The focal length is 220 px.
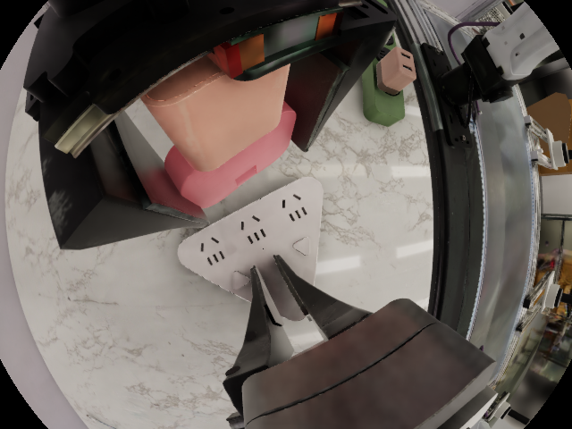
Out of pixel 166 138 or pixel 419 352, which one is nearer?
pixel 419 352

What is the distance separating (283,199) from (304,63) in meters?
0.138

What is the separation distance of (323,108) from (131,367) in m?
0.366

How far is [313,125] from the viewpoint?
9.5cm

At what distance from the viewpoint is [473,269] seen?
29.0 cm

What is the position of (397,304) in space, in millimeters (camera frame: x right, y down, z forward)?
(21, 17, 36)

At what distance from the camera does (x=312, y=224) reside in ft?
0.648

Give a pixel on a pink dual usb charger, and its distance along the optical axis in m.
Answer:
(396, 73), 0.175 m

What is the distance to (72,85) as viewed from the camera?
0.71 inches

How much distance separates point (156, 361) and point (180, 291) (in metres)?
0.120

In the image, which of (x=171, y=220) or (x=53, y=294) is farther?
(x=53, y=294)

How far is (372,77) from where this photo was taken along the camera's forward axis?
0.717 feet

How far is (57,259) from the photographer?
7.11 inches

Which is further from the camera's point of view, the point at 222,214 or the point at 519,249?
the point at 519,249

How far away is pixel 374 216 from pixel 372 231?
1.8 cm

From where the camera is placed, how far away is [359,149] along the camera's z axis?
0.803ft

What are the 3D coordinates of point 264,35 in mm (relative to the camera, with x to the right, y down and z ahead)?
(-4, -33, 31)

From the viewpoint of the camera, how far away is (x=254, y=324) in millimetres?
117
